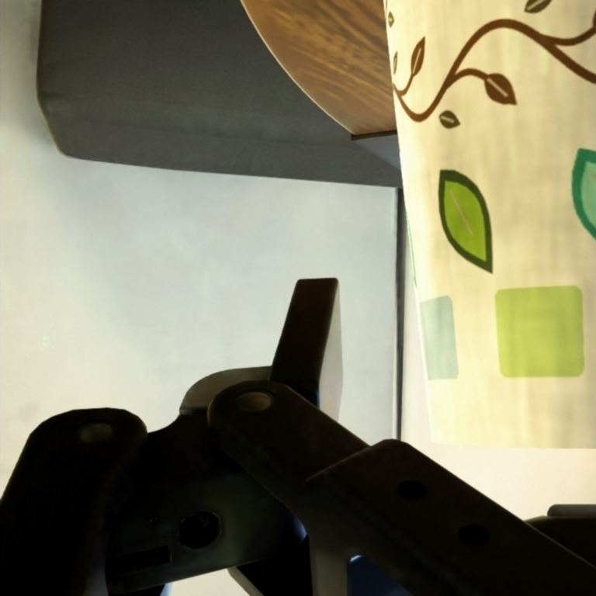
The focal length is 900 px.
Operator: From fingertips to the spot at (452, 38), what's the distance, in mm? Reply in plain English.
Robot: Approximately 52 mm.
Operator: How does the arm need to move the fingertips, in the gripper frame, to reach the spot at (508, 35), in mm? Reply in plain English.
Robot: The fingertips need to go 13 mm to the left, 46 mm up and 7 mm forward.
